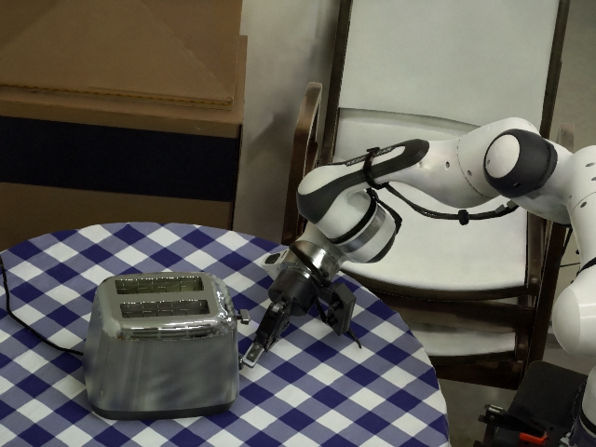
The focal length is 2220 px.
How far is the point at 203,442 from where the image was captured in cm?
348.3

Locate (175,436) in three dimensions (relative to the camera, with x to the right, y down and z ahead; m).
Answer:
(-0.193, 0.335, 3.488)

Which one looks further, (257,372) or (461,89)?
(461,89)

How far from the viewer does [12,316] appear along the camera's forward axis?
12.031 feet

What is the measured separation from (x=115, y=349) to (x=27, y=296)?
36.6 centimetres

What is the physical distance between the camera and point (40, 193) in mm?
4297

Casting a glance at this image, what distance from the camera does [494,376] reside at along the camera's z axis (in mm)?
4358

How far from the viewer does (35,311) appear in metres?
3.704

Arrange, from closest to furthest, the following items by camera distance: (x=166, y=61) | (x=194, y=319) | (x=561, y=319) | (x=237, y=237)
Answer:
(x=561, y=319), (x=194, y=319), (x=237, y=237), (x=166, y=61)

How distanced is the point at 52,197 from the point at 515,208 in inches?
45.77

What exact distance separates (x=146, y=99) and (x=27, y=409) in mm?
895

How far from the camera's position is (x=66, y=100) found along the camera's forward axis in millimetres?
4199

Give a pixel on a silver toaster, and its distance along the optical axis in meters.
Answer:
(182, 360), 3.447 meters

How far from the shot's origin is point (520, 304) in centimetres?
435.7

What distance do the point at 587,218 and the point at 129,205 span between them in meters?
1.348

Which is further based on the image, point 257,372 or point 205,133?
point 205,133

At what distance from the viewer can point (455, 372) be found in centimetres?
436.4

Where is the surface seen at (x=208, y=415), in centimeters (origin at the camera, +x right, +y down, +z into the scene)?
(-14.3, 30.7, 353.5)
